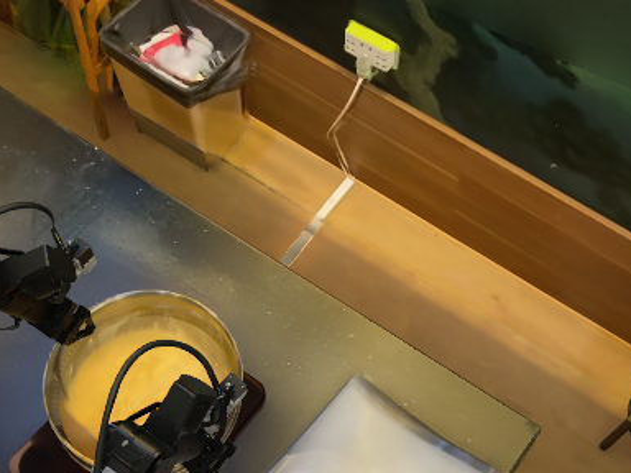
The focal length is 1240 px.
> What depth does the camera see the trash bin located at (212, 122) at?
It's about 3.29 m away.
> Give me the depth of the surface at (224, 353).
I'd estimate 1.99 m.
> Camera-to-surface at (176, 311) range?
2.03 m, roughly.
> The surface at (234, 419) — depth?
Depth: 1.92 m.
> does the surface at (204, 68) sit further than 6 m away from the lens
no
